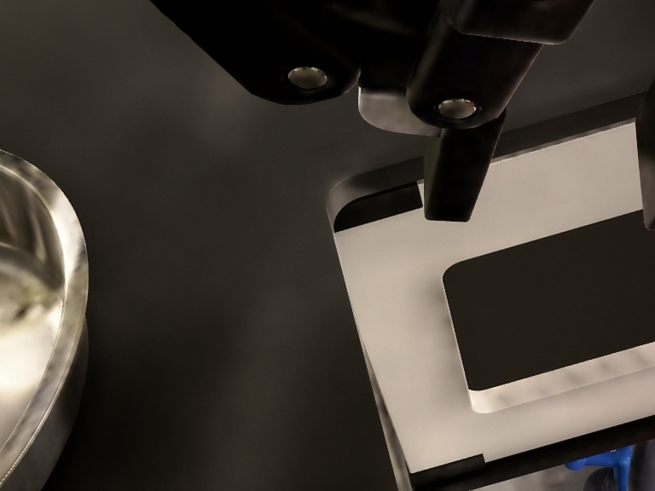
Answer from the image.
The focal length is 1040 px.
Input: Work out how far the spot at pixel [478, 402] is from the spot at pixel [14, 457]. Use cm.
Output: About 19.0 centimeters.
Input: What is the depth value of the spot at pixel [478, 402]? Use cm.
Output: Roughly 33.9 centimeters from the viewpoint.
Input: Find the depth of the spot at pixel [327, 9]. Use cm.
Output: Looks like 11.6 centimeters.
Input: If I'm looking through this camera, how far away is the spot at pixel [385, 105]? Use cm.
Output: Roughly 13.5 centimeters.
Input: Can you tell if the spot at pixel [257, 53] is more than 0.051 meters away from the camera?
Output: Yes.
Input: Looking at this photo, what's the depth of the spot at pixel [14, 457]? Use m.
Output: The camera is 0.181 meters from the spot at pixel [14, 457].
